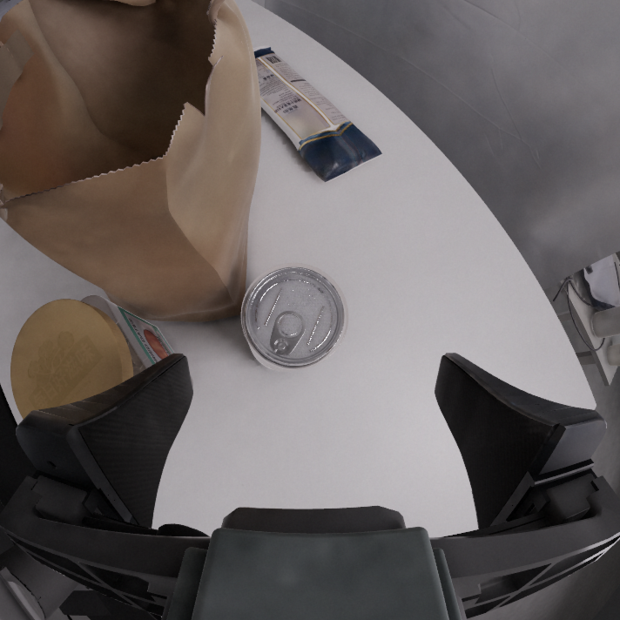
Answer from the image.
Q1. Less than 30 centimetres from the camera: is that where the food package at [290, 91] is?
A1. No

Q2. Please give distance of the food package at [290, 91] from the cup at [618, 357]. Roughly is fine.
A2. About 0.94 metres

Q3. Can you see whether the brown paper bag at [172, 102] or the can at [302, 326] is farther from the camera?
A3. The brown paper bag

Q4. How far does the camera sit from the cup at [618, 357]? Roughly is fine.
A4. About 0.54 metres

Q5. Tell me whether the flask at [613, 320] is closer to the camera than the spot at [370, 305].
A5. No

